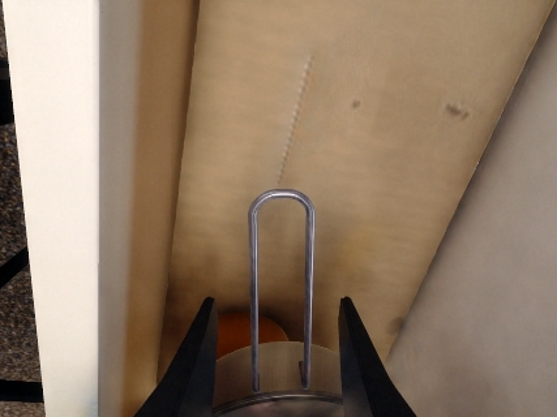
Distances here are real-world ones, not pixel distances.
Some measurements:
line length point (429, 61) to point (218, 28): 8.9 cm
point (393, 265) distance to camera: 17.7 cm
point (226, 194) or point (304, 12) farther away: point (226, 194)
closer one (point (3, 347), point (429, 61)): point (429, 61)
